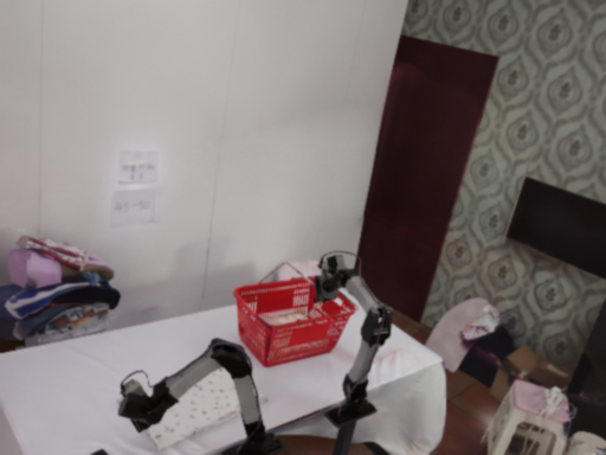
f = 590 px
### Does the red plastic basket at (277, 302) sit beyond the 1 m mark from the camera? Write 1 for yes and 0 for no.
1

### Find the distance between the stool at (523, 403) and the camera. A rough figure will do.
3.1 m, roughly.

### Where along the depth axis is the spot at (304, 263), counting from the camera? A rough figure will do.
Its depth is about 4.0 m.

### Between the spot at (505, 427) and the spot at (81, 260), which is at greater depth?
That would be the spot at (505, 427).

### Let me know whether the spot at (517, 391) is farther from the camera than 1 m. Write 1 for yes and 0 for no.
1

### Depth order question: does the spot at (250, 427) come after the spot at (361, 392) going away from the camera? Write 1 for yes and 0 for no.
0

